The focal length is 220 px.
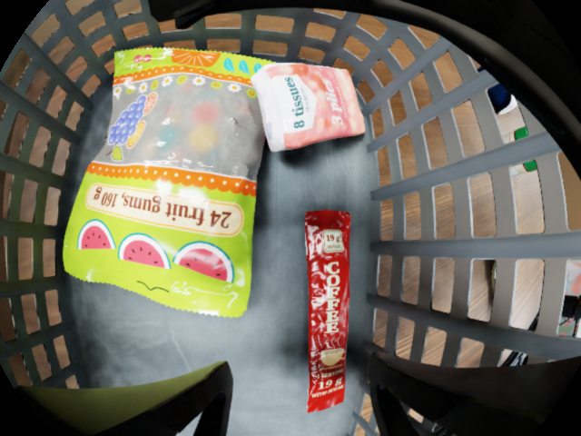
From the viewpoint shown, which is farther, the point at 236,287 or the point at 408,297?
the point at 408,297

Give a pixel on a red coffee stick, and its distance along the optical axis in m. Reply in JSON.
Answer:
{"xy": [323, 365], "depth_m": 0.130}

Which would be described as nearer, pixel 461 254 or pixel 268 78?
pixel 461 254

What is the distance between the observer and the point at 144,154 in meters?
0.106

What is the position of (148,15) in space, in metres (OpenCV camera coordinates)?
(-0.096, -0.136, 0.084)

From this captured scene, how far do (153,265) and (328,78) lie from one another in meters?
0.158

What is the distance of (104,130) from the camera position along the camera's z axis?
13.0 cm

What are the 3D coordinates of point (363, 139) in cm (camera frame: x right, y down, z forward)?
(5.6, -6.0, 15.9)

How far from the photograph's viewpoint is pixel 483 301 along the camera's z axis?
222mm

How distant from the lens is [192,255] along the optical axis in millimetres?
113

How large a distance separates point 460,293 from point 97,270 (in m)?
0.205

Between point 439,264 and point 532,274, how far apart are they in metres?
0.379

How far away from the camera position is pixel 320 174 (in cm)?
16.0

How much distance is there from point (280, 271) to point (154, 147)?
4.38 inches

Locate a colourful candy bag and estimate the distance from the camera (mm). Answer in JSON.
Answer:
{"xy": [150, 172], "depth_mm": 105}

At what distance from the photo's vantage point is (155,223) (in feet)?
0.348

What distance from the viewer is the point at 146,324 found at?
0.125 metres

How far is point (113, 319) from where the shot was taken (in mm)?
119
